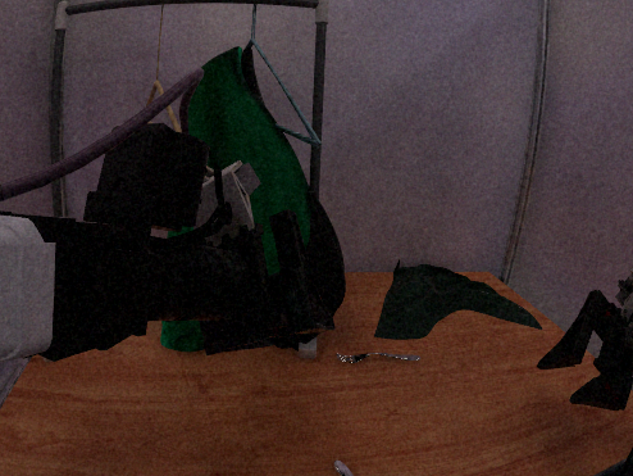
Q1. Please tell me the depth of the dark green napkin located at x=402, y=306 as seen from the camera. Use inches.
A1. 32.5

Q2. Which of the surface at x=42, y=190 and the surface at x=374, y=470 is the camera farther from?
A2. surface at x=42, y=190

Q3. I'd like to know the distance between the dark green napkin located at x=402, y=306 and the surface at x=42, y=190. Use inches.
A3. 32.8

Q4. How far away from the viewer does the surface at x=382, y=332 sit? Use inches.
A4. 28.2

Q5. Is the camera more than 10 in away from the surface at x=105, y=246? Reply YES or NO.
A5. NO

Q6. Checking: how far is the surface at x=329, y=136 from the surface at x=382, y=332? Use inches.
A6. 17.7

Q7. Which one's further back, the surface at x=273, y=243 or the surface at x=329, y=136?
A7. surface at x=329, y=136

